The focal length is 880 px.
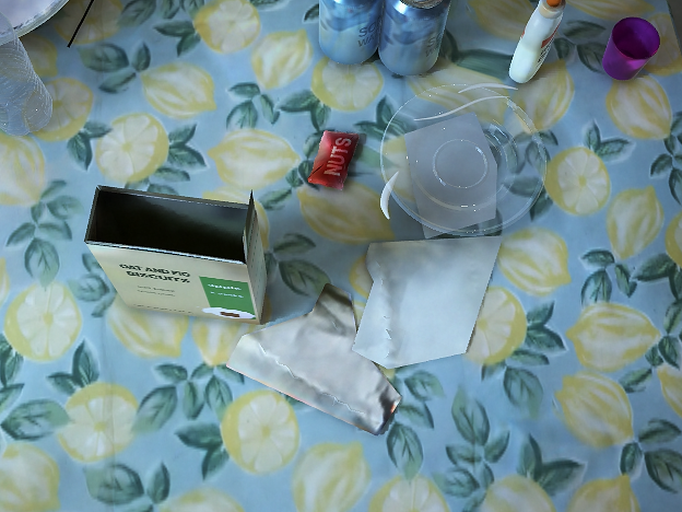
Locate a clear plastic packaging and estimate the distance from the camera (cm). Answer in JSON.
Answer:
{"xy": [456, 148], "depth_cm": 93.0}

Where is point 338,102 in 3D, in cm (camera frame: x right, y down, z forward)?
(-0.3, -16.5, 94.9)

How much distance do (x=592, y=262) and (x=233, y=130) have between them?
0.397 m

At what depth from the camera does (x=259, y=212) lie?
0.903 m

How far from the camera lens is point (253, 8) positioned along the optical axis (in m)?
0.985

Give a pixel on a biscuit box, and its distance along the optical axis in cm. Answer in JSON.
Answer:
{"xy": [151, 271], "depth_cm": 74.9}

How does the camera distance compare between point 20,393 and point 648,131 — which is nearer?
point 20,393

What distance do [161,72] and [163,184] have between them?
132 mm

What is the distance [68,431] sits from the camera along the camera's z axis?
0.822 metres

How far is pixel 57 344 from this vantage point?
85.0 cm

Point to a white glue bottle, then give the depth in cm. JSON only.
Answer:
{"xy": [533, 38], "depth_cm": 88.8}

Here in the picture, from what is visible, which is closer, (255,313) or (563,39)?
(255,313)

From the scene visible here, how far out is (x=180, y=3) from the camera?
3.234 ft

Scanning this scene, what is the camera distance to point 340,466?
0.818 meters

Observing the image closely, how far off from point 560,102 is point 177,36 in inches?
16.70

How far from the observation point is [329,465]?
0.818 m

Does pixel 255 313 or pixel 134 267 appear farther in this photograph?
pixel 255 313

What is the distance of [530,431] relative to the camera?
2.736ft

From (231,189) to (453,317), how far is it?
262 millimetres

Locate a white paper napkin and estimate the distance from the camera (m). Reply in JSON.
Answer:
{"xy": [443, 299], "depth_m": 0.875}

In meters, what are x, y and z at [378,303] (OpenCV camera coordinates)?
(0.037, 0.047, 0.868)

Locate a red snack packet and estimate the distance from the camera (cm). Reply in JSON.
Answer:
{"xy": [341, 150], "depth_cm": 91.5}

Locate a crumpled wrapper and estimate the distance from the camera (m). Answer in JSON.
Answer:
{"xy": [302, 361], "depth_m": 0.848}
